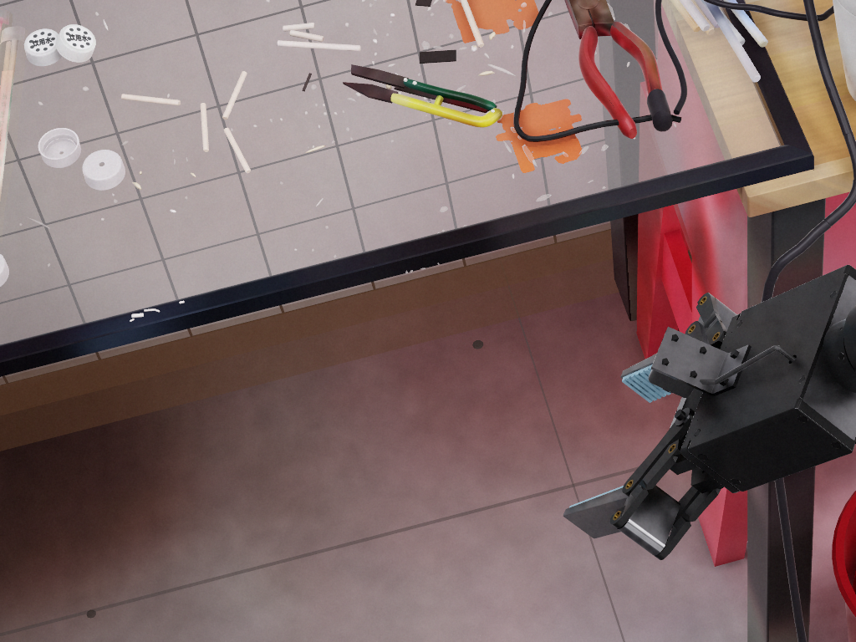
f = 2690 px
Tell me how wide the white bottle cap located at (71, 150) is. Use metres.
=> 0.03
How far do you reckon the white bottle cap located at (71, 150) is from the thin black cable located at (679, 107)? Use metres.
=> 0.45
